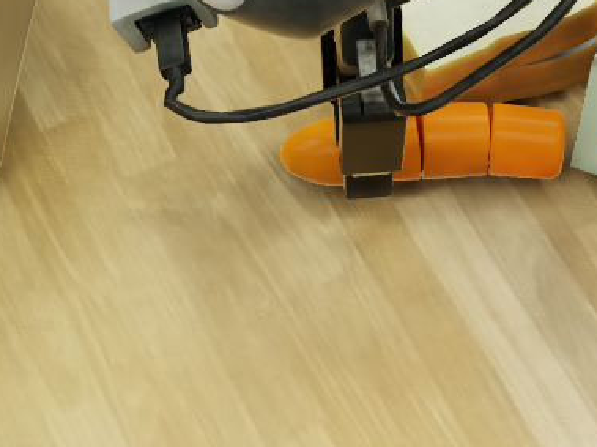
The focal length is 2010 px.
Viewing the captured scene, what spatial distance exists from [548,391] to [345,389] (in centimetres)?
8.9

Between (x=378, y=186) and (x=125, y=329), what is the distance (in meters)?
0.13

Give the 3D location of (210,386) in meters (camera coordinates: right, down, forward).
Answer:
(-0.039, 0.072, 0.886)

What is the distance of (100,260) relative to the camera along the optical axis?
0.93 meters

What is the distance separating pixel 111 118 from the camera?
0.98m

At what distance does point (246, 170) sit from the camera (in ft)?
3.14

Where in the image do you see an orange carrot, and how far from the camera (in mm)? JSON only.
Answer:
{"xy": [467, 147], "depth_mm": 926}

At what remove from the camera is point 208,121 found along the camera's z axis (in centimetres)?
72.8

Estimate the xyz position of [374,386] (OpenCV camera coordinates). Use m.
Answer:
(0.033, 0.072, 0.884)

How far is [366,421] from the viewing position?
0.87 meters

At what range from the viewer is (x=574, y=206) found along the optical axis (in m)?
0.94

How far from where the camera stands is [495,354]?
89.3 cm

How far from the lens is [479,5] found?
96.1cm
